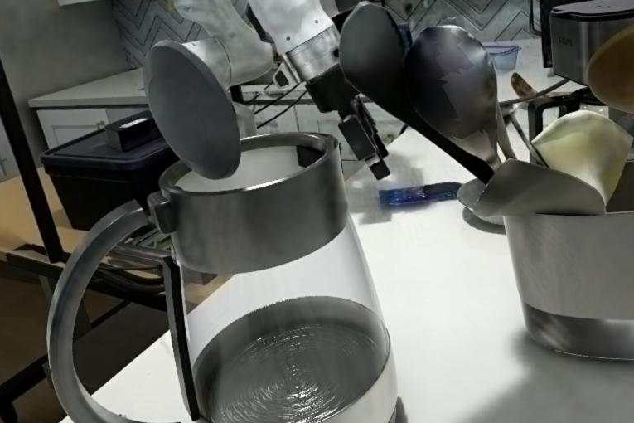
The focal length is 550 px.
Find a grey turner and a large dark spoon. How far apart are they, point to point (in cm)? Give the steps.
Grey turner: pixel (519, 184), depth ≈ 39.6 cm
Large dark spoon: pixel (442, 86), depth ≈ 39.3 cm
Difference across the image ≈ 8.9 cm
Depth difference = 39.6 − 39.3 = 0.3 cm
Total distance = √(difference across the image² + depth difference²) = √(8.9² + 0.3²) = 8.9 cm
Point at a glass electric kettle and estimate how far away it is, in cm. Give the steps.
Pixel: (279, 256)
Edge pixels: (164, 276), (358, 237)
Span in the image = √((358 − 164)² + (276 − 237)²) = 198 px
Real span ≈ 13.0 cm
Depth = focal length × real span ÷ span in the image = 550 × 13.0 ÷ 198 = 36.1 cm
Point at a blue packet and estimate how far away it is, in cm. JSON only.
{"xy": [393, 194], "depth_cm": 82.8}
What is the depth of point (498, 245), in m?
0.666
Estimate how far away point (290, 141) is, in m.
0.428
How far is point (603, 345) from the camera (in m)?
0.457
